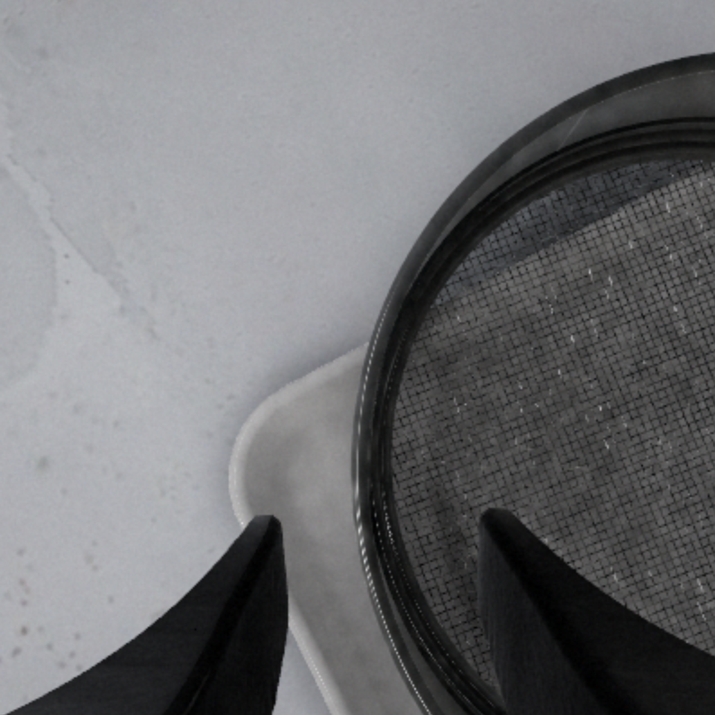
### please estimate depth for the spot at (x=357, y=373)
19.3 cm

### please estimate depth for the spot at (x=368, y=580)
14.2 cm

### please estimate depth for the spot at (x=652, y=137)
18.7 cm

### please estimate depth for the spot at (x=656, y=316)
20.4 cm

